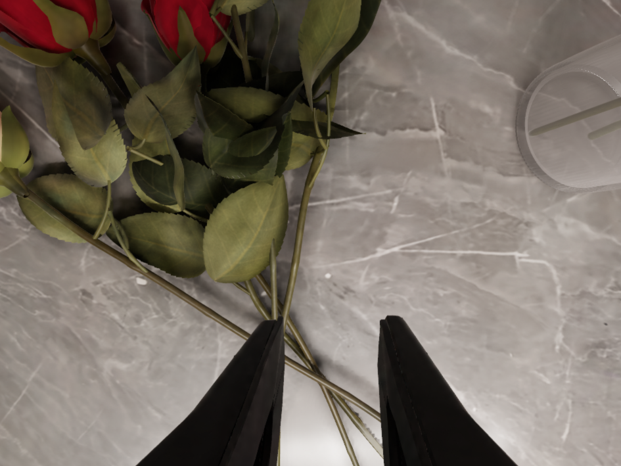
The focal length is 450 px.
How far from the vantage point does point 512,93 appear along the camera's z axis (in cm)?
28.2

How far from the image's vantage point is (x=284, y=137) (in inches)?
8.83

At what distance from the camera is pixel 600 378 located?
0.294 m

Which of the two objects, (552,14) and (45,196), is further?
(552,14)

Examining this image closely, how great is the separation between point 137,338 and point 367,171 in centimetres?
16.7

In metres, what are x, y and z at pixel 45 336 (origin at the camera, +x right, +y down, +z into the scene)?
(-0.148, 0.058, 0.265)

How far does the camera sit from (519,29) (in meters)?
0.281

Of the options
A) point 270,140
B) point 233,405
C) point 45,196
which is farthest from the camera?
point 45,196

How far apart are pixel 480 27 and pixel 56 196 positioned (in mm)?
269

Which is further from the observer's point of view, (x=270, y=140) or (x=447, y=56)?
(x=447, y=56)

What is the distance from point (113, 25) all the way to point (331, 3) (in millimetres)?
122

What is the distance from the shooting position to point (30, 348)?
0.265 m

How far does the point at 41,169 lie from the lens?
0.859 feet

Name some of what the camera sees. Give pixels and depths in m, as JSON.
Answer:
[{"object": "clear glass vessel", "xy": [596, 123], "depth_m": 0.213}]

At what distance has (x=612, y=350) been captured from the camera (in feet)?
0.965

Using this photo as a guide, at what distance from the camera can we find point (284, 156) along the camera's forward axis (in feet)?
0.758

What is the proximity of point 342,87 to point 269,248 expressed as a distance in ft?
0.360

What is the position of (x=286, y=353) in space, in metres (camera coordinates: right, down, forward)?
(-0.014, 0.073, 0.277)
